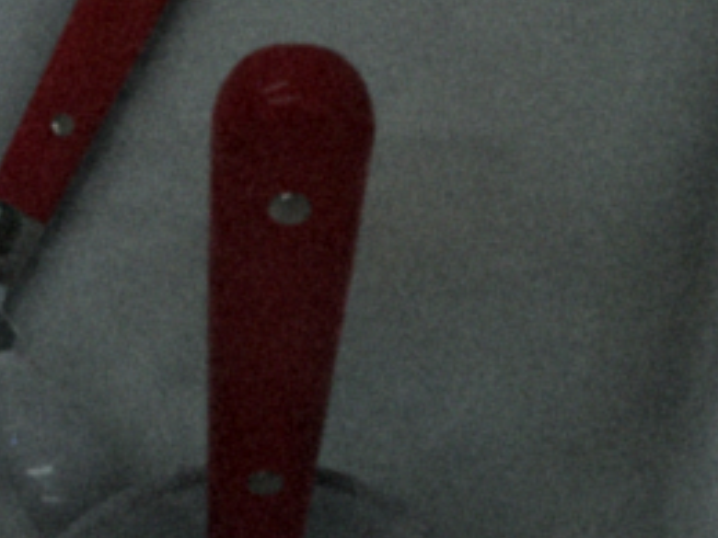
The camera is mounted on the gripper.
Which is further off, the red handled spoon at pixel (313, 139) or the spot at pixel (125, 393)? spot at pixel (125, 393)
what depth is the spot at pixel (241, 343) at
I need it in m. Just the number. 0.207
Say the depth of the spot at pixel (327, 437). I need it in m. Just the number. 0.341
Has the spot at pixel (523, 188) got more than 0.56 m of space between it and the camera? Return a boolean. False
